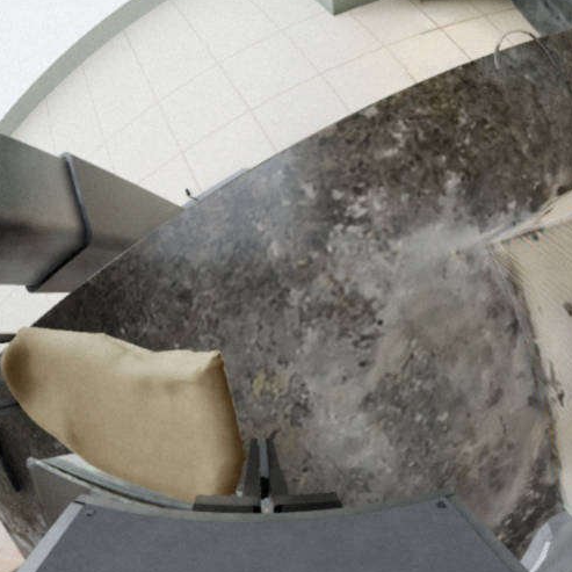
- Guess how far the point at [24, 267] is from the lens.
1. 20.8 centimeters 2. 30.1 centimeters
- 2
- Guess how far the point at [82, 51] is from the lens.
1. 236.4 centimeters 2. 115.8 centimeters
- 2
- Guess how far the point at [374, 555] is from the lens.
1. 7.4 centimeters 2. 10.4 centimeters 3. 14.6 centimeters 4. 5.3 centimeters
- 1
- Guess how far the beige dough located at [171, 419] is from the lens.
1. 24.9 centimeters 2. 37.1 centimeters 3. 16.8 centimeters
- 3
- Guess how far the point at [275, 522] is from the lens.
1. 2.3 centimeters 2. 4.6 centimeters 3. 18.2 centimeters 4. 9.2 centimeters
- 4
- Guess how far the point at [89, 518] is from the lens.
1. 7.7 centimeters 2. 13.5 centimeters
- 1
